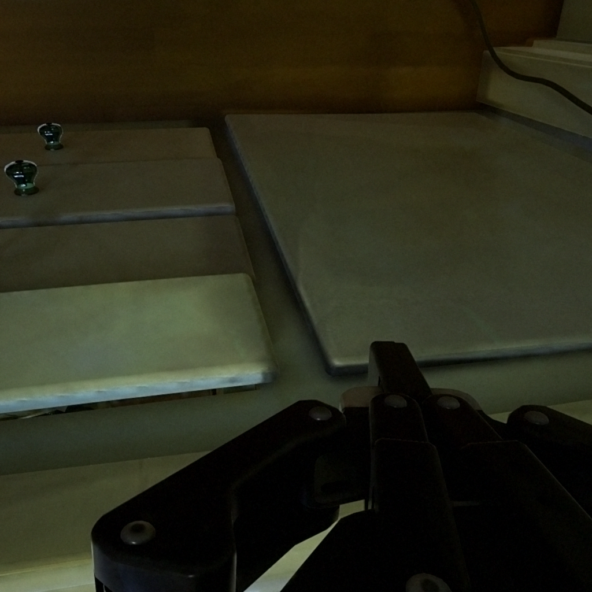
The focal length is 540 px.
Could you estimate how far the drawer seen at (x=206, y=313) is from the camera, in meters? Depth: 0.36 m.
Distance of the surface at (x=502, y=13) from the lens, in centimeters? Roughly 103 cm.
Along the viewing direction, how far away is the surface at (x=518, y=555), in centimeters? That's 8 cm.
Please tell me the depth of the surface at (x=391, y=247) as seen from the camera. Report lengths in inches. Approximately 19 in.
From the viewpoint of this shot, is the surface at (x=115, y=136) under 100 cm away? Yes.
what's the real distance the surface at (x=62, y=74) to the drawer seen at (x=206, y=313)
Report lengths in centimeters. Best guess: 76 cm.
